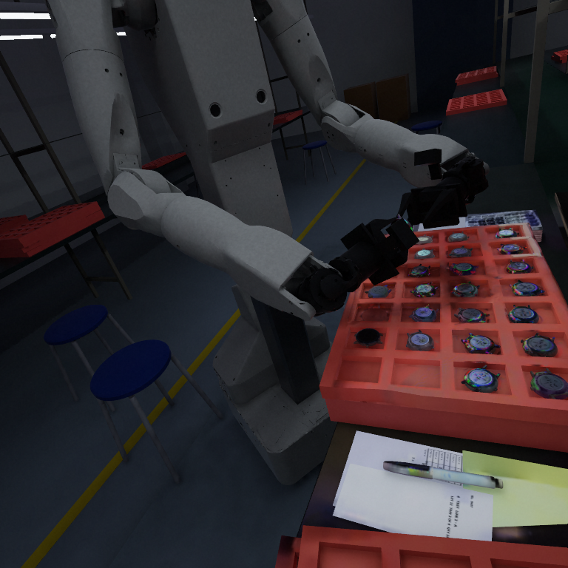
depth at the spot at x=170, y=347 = 2.3 m
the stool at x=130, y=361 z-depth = 1.4 m
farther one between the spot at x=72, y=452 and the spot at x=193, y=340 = The spot at x=193, y=340
